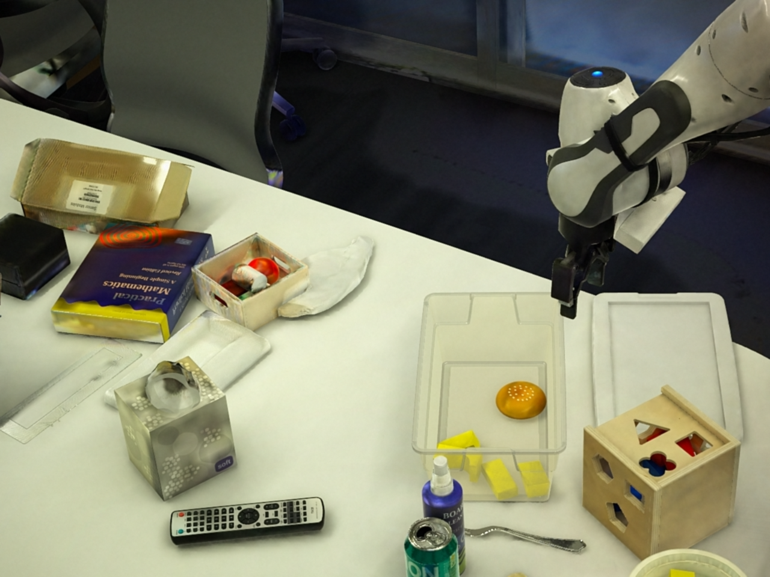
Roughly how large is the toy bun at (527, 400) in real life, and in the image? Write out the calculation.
True span ≈ 7.2 cm
Opposite edges: (495, 400), (546, 400)
Span in the image = 546 - 495 = 51 px
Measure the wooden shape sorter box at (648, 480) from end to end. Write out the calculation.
True span ≈ 22.1 cm
Opposite edges: (588, 512), (733, 436)
Span in the image = sqrt((733 - 588)^2 + (512 - 436)^2) = 164 px
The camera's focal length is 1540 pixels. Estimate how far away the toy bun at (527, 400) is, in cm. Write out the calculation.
Distance = focal length * true span / span in the image = 1540 * 7.2 / 51 = 217.4 cm
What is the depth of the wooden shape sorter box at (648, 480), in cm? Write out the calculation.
Distance = focal length * true span / span in the image = 1540 * 22.1 / 164 = 207.5 cm
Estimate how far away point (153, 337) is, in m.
2.360
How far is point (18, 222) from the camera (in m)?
2.532
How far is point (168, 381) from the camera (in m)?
2.109
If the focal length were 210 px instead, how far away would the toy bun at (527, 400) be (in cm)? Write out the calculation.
Distance = focal length * true span / span in the image = 210 * 7.2 / 51 = 29.6 cm
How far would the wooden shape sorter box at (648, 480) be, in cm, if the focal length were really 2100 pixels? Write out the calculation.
Distance = focal length * true span / span in the image = 2100 * 22.1 / 164 = 283.0 cm
